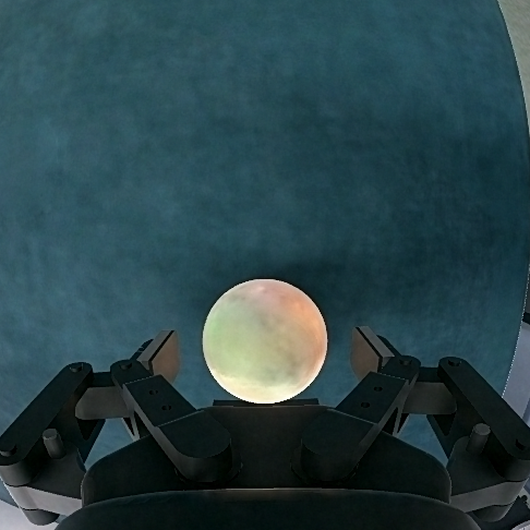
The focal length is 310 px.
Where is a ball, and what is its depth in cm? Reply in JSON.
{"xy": [287, 344], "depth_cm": 12.5}
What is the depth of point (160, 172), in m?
0.175
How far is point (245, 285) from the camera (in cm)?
14.8
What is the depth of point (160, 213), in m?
0.178
